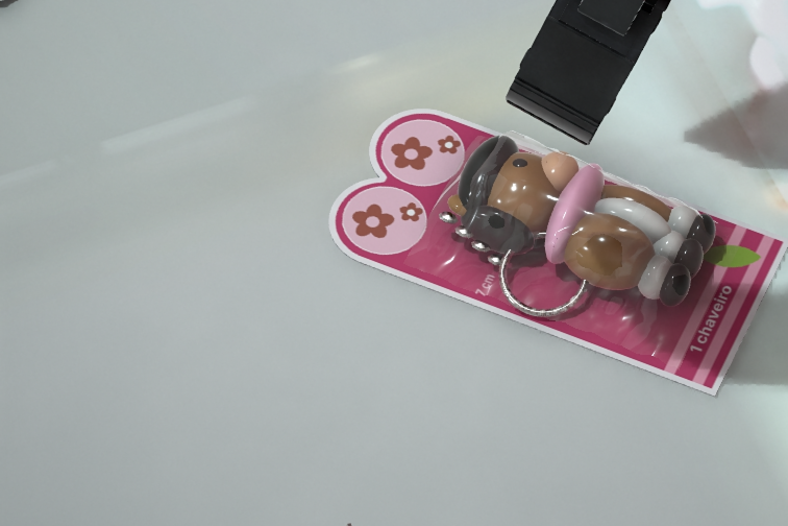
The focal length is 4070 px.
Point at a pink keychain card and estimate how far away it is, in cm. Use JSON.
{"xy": [657, 262], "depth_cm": 119.2}
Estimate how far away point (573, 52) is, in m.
1.07
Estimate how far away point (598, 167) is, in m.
1.21
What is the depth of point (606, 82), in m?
1.07
